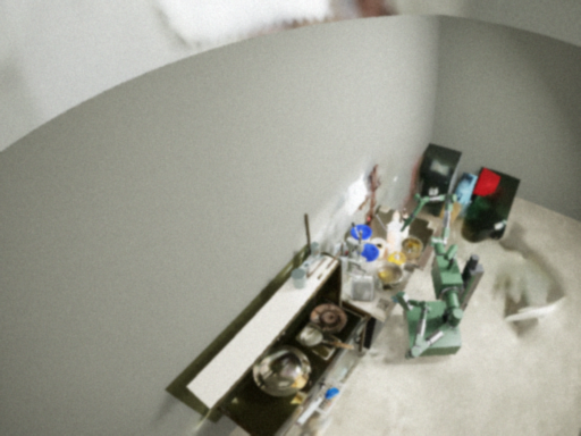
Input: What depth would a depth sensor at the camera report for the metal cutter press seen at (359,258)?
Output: I'd say 2.12 metres.
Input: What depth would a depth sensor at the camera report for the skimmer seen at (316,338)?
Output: I'd say 1.94 metres.
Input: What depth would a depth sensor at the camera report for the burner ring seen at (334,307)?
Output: I'd say 2.17 metres.
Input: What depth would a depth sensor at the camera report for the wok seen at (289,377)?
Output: I'd say 1.65 metres.
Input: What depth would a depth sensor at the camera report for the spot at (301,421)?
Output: I'd say 1.69 metres.
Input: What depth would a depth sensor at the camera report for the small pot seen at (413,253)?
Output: I'd say 2.47 metres.
